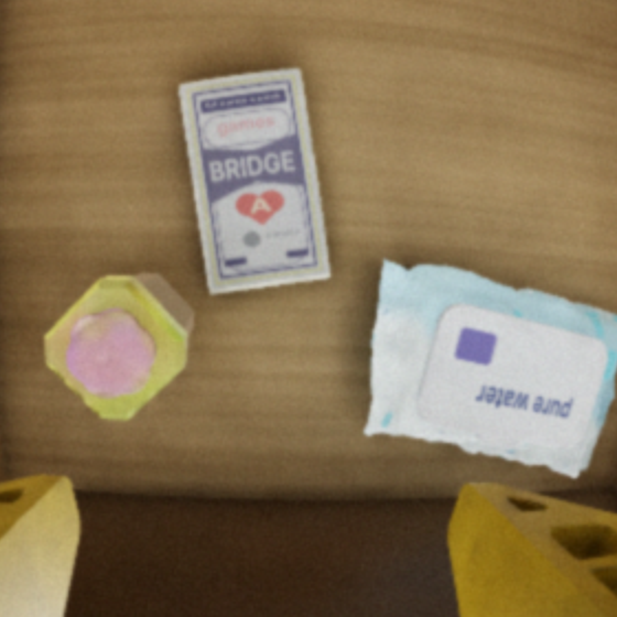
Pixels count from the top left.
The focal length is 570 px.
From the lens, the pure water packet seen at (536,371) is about 250 millimetres away.
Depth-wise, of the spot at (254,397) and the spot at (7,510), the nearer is the spot at (7,510).
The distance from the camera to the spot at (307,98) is 265 millimetres.
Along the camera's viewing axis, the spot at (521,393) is 251 millimetres out.
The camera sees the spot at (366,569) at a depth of 230 millimetres.
